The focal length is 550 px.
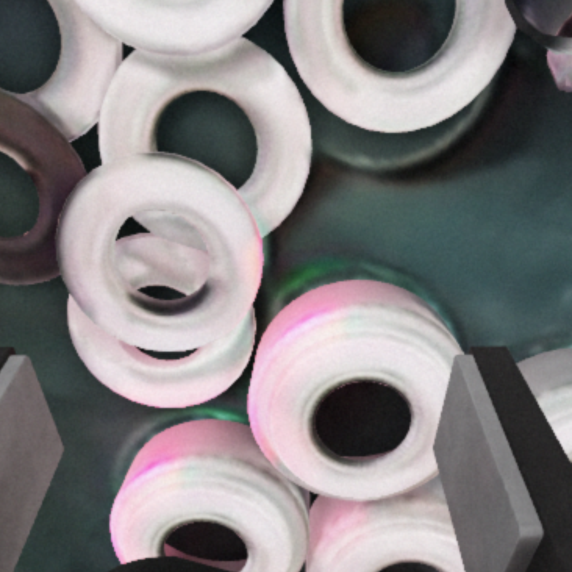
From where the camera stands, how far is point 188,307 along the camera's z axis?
16.1 centimetres

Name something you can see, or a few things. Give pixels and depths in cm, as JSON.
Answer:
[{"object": "washer", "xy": [130, 308], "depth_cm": 16.2}]

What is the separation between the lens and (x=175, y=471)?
0.169 m

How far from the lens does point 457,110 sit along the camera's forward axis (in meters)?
0.147

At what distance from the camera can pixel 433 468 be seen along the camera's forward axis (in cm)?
15.8

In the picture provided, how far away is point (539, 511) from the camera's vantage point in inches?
2.77

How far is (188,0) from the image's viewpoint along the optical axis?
13.5cm

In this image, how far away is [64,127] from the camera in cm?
15.2

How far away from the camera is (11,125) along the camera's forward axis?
0.489ft
